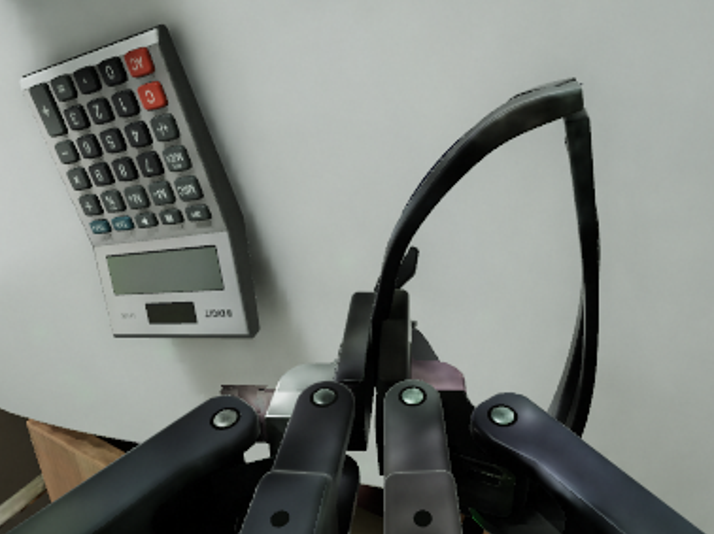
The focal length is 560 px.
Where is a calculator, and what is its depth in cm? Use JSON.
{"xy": [180, 229], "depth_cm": 26.7}
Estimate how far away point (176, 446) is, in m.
0.103
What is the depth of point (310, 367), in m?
0.129
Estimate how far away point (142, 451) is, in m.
0.102
